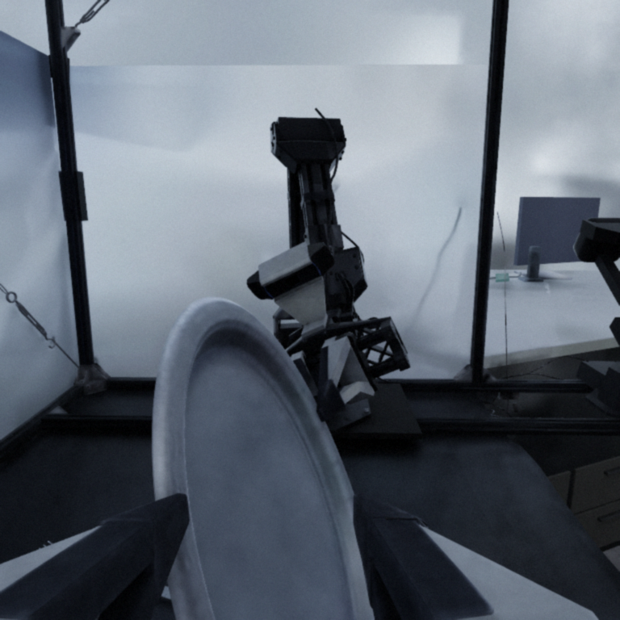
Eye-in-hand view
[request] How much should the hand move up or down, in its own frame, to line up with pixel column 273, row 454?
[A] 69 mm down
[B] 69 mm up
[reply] [A]
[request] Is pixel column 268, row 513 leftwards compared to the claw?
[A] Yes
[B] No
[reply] [A]
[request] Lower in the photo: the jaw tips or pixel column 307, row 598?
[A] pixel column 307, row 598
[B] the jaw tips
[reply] [A]
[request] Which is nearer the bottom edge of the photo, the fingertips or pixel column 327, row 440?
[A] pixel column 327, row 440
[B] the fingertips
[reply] [B]
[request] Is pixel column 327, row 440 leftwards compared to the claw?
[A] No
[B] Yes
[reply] [A]
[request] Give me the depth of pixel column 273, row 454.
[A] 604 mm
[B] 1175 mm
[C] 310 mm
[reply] [C]
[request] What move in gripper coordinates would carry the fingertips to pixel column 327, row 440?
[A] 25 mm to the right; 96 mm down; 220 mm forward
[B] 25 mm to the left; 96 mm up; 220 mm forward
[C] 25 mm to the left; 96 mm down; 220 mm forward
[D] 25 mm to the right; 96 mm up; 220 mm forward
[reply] [A]
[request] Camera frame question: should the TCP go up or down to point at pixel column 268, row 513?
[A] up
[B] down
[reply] [B]
